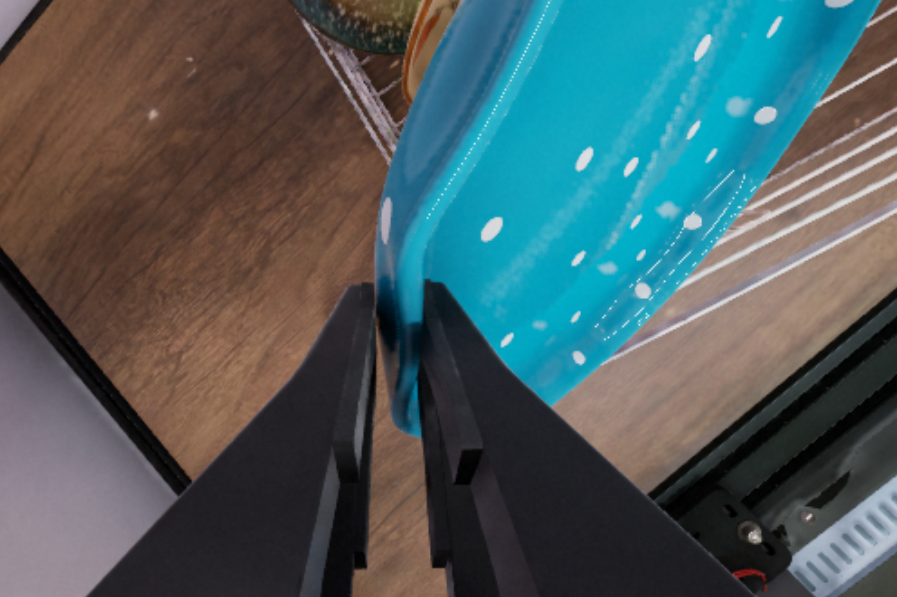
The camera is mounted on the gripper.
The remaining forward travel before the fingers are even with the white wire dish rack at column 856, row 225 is 11 cm.
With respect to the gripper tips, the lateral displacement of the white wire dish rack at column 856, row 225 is 24 cm to the right.
